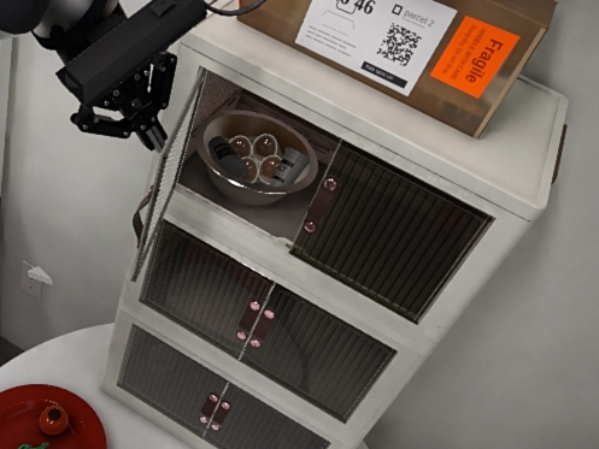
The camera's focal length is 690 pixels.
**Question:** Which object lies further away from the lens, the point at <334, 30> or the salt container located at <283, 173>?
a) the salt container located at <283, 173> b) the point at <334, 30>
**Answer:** a

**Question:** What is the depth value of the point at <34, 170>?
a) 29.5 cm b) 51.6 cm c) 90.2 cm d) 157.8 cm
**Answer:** d

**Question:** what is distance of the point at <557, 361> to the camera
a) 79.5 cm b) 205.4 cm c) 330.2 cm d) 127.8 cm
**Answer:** d

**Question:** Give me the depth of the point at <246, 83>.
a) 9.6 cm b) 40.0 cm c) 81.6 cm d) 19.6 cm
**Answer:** c

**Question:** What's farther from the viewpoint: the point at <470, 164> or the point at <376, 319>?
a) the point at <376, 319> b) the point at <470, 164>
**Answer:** a

